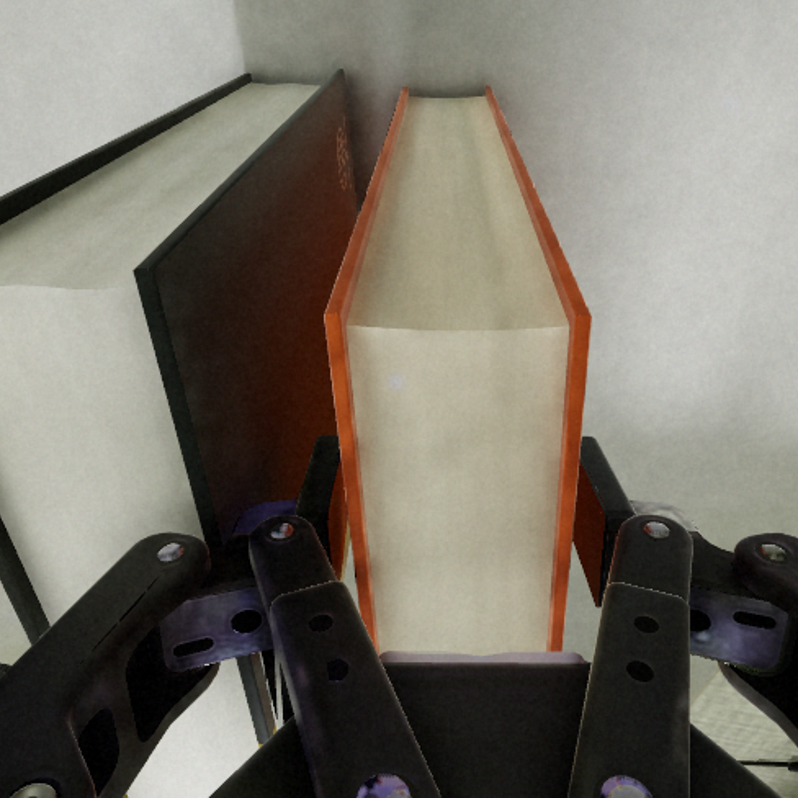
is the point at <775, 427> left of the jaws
No

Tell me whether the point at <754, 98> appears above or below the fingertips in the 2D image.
Above

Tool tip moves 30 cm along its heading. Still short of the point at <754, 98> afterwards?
No

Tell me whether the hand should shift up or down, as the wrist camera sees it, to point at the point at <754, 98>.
Up

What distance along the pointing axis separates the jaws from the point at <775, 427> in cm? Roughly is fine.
Roughly 21 cm

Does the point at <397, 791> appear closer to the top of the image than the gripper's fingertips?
No

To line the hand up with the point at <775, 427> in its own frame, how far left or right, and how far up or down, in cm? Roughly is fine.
21 cm to the right; 10 cm down

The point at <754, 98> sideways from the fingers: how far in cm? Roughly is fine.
15 cm to the right

